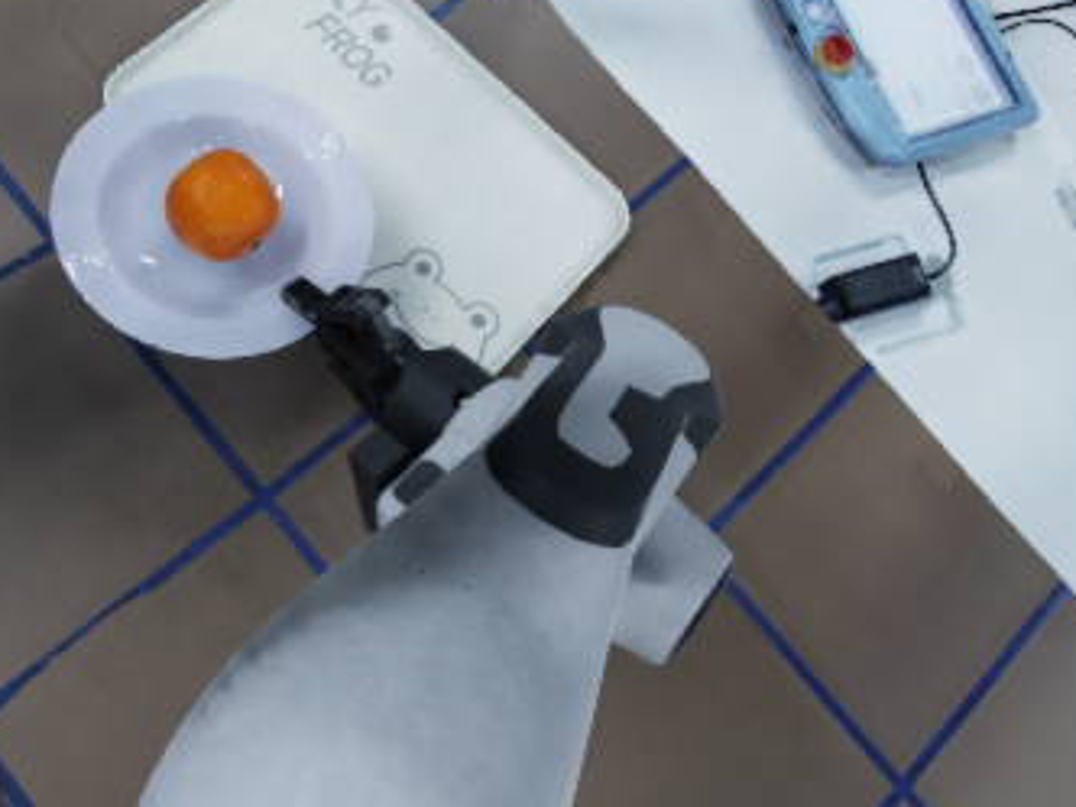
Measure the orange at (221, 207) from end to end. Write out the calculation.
Physical size ≈ 7.4 cm
Endpoints: (183, 246), (260, 168)
Size in the image = √((260 - 183)² + (246 - 168)²) = 110 px
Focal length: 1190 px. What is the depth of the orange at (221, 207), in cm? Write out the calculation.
Depth = focal length × physical size / size in the image = 1190 × 7.4 / 110 = 80.1 cm
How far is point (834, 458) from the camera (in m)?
0.98
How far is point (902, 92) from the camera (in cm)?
120.2
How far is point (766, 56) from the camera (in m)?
1.22
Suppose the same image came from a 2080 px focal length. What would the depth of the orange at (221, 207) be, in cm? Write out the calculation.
Depth = focal length × physical size / size in the image = 2080 × 7.4 / 110 = 139.9 cm
